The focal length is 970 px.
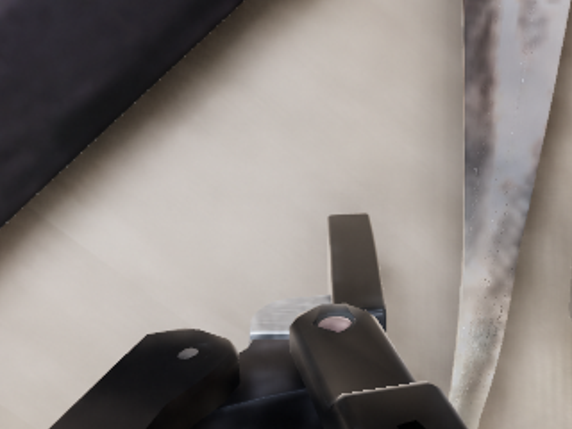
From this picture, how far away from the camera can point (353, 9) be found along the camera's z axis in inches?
6.54

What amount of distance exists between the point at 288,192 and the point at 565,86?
52 millimetres

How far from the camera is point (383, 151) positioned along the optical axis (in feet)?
0.58

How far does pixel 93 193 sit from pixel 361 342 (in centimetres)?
7.8

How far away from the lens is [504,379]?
0.636 feet

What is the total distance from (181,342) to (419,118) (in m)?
0.07

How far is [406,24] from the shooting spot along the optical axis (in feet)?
0.55

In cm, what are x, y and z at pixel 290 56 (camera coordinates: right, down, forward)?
(0.1, -2.7, 16.9)

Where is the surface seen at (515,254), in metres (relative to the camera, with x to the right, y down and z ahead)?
(0.039, 0.007, 0.166)

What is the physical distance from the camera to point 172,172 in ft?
0.58

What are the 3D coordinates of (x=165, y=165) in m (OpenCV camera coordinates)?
(-0.022, -0.009, 0.177)

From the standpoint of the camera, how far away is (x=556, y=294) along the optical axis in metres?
0.19

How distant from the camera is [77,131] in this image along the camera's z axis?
162mm

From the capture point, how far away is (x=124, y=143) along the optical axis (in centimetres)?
17.5

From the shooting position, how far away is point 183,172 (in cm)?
17.7
